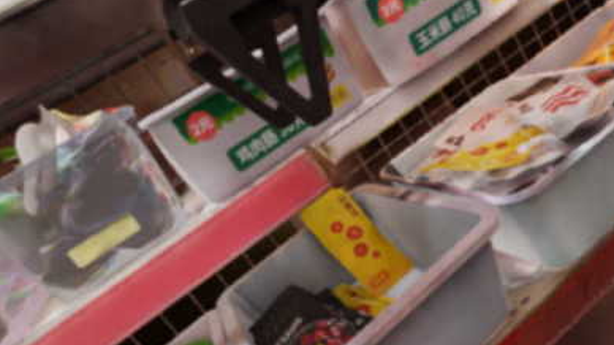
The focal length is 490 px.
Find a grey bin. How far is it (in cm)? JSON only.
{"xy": [437, 331], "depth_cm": 44.4}
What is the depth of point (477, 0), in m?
0.494
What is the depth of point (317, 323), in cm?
51.8
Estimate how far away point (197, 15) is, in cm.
23.0
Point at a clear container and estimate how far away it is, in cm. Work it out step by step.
Pixel: (113, 182)
Edges: (45, 153), (115, 272)
Apparent span = √((115 − 45)² + (272 − 153)²) = 138 px
True span ≈ 11.3 cm
Depth = focal length × true span ÷ apparent span = 490 × 11.3 ÷ 138 = 40.1 cm
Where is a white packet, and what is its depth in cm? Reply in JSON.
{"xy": [584, 98], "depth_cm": 52.6}
